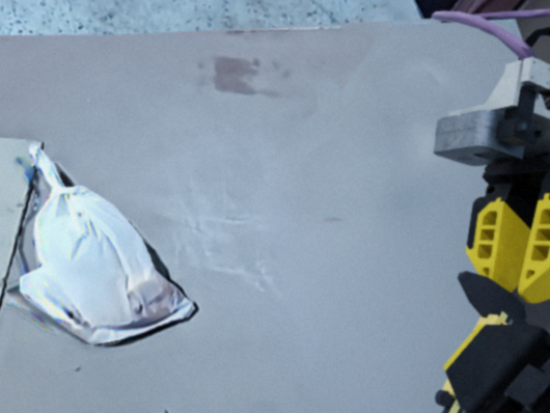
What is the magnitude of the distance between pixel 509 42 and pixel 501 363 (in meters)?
0.20

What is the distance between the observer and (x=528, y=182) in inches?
17.97

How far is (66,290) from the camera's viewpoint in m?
0.48

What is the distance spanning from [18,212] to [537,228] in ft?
1.36

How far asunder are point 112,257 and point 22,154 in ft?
0.53

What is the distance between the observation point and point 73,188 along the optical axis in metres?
0.52

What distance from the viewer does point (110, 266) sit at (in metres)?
0.50

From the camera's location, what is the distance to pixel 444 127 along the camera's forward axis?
434 millimetres

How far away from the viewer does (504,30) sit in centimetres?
42.8

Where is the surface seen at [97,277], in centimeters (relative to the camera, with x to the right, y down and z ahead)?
(-14.5, 5.8, 49.1)

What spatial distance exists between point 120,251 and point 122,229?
0.02 metres

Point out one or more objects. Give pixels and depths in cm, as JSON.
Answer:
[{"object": "white plastic bag", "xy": [88, 290], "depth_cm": 48.6}]

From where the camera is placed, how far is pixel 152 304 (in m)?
0.51

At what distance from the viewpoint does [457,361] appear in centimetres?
38.1

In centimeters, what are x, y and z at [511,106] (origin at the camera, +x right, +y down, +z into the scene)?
(14.0, -5.9, 41.0)
